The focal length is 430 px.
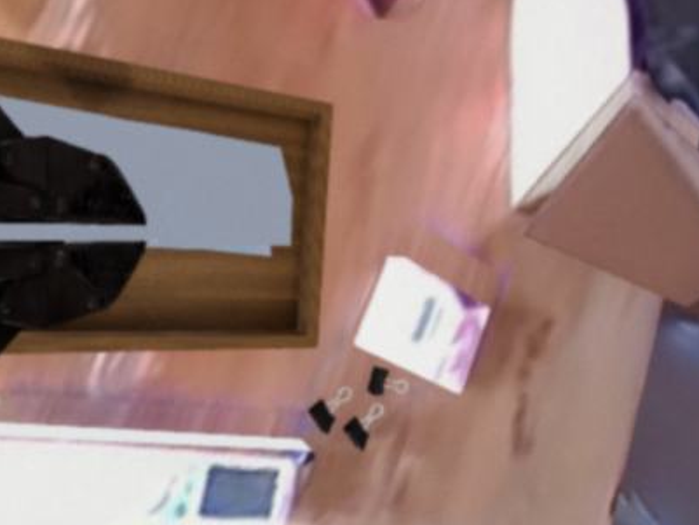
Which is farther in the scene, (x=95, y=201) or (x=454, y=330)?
(x=454, y=330)

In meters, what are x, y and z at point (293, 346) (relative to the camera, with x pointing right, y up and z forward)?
(-0.041, -0.052, 0.278)

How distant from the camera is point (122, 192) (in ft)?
0.51

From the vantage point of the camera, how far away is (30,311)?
105 millimetres

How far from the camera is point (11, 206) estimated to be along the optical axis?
9.4 centimetres

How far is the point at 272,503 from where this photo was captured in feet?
0.93

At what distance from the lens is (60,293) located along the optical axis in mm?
118

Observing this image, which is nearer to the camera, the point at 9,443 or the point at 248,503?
the point at 9,443

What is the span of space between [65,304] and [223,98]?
172mm

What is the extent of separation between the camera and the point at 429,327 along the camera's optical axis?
345mm

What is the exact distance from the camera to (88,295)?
0.13 metres

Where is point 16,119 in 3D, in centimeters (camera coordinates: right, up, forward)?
(-15.1, 6.4, 16.6)

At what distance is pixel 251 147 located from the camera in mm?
227

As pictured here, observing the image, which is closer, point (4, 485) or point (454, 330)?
point (4, 485)

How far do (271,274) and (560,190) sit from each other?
27.9cm

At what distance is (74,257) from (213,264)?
5.40 inches

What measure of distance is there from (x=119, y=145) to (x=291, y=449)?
0.22m

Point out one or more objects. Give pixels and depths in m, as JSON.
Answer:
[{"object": "small white box", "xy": [426, 320], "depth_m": 0.343}, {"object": "wooden tray wall", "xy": [2, 46], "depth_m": 0.183}, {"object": "long white box", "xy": [46, 515], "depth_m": 0.216}]
